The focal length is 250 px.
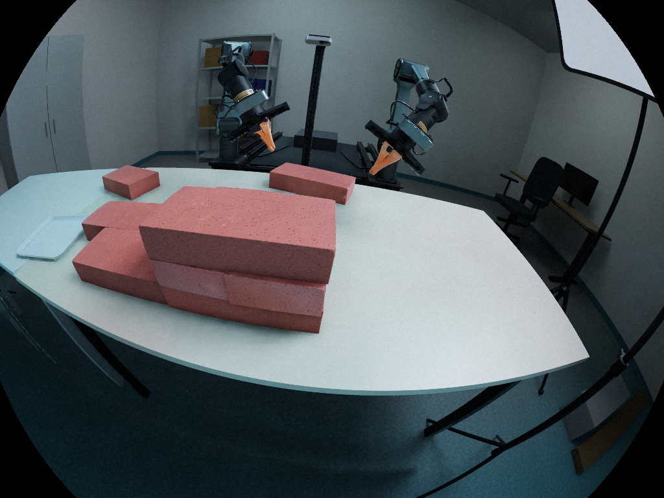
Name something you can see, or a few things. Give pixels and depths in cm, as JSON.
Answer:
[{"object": "red brick", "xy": [202, 230], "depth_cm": 24.1}, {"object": "light blue tray", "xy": [65, 233], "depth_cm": 38.2}]

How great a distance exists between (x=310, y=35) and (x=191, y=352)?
909 mm

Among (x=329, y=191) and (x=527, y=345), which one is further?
(x=329, y=191)

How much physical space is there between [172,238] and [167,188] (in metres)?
0.56

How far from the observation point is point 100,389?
2.093 feet

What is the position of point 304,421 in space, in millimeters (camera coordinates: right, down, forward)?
(-110, 690, 815)

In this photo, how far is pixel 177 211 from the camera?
265mm

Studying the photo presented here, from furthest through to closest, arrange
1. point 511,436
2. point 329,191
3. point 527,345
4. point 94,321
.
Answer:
point 511,436 → point 329,191 → point 527,345 → point 94,321

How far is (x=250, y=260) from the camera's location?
25.7 centimetres

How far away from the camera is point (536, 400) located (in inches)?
34.38

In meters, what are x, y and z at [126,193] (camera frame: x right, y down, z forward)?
(-0.622, -0.168, 0.550)

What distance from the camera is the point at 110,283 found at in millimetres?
296

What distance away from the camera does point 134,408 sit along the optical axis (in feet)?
2.12

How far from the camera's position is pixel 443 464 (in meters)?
0.67

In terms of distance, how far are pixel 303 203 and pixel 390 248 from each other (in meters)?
0.28

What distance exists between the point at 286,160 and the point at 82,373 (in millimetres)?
1484

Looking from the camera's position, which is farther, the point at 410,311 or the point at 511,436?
the point at 511,436

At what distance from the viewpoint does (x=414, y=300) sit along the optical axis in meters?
0.41
